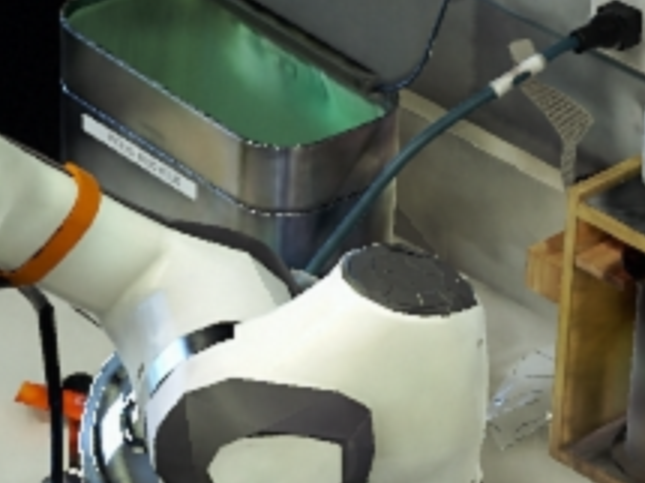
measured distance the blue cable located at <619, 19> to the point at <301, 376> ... 2.0ft
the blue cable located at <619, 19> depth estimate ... 8.3ft
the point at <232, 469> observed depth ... 6.5ft
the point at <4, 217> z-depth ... 6.5ft
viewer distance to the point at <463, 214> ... 8.9ft
